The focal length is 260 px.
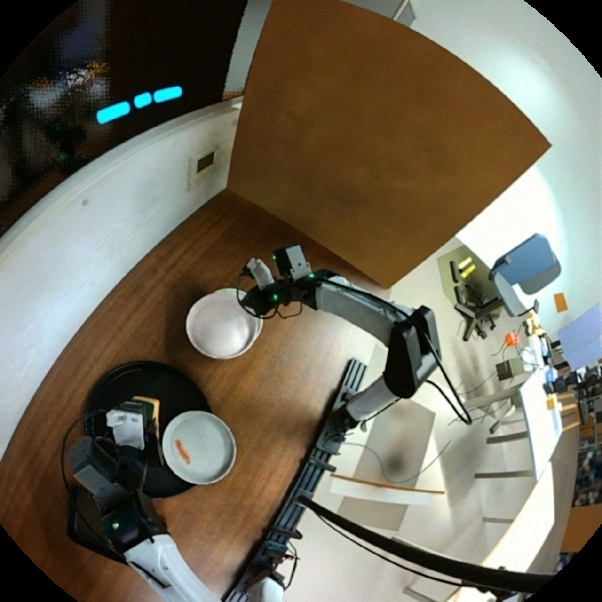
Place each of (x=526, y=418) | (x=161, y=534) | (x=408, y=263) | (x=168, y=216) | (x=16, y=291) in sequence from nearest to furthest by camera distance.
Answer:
(x=161, y=534)
(x=16, y=291)
(x=168, y=216)
(x=408, y=263)
(x=526, y=418)

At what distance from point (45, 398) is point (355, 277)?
3.668 ft

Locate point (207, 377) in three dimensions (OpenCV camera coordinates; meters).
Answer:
(-0.248, 0.202, 0.632)

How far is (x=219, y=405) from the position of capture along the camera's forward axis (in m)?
0.611

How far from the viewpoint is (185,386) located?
598mm

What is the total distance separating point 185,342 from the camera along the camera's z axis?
65.2cm

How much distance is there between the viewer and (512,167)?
0.434 meters

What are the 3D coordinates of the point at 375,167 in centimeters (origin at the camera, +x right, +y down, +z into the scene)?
(21.2, -38.0, 64.5)

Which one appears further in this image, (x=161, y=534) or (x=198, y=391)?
(x=198, y=391)

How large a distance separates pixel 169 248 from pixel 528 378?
6.952 feet

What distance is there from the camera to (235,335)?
0.652 m

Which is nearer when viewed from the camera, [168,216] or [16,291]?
[16,291]

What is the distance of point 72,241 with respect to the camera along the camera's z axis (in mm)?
392

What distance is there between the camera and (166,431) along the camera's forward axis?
20.24 inches

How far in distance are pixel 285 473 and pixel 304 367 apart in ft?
1.030

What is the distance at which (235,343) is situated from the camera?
64.1 cm

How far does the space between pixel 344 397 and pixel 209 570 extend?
643 mm
